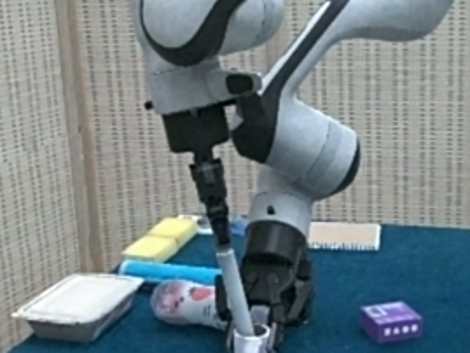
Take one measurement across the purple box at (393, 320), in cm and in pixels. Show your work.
Real size ≈ 9.5 cm
Opposite edges: (359, 326), (420, 317)
Apparent size = √((420 − 359)² + (326 − 317)²) = 62 px
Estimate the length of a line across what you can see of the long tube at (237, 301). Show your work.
Real size ≈ 11.1 cm
Opposite edges: (225, 253), (246, 336)
Apparent size = √((246 − 225)² + (336 − 253)²) = 86 px
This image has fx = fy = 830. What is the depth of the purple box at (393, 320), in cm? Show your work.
Depth = focal length × real size ÷ apparent size = 830 × 9.5 ÷ 62 = 127.2 cm
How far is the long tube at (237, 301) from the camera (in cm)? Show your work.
Depth = focal length × real size ÷ apparent size = 830 × 11.1 ÷ 86 = 107.1 cm
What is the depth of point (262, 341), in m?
1.031
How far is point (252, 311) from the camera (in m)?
1.215
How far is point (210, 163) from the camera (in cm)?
95.1
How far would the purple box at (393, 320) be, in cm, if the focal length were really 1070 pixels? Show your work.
Depth = focal length × real size ÷ apparent size = 1070 × 9.5 ÷ 62 = 164.0 cm
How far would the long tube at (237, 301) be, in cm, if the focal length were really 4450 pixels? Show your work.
Depth = focal length × real size ÷ apparent size = 4450 × 11.1 ÷ 86 = 574.4 cm
